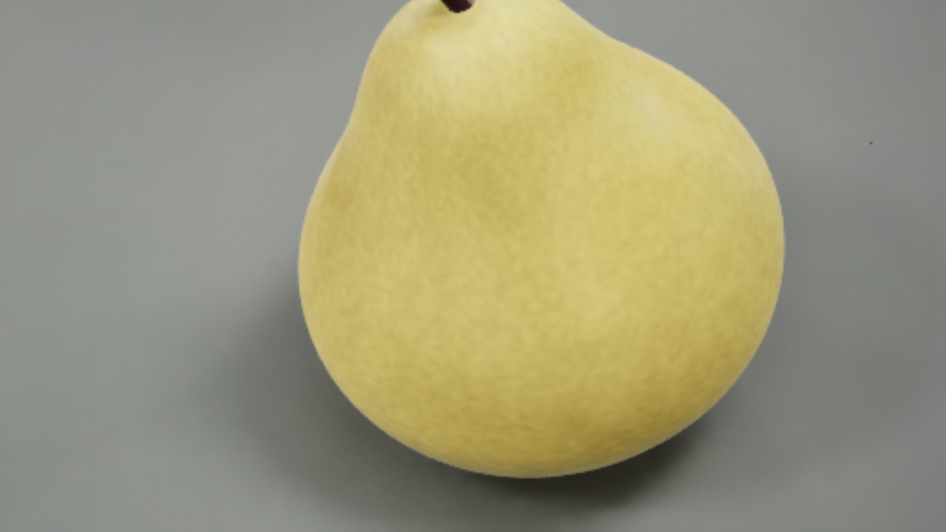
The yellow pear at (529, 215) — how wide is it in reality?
~7.2 centimeters
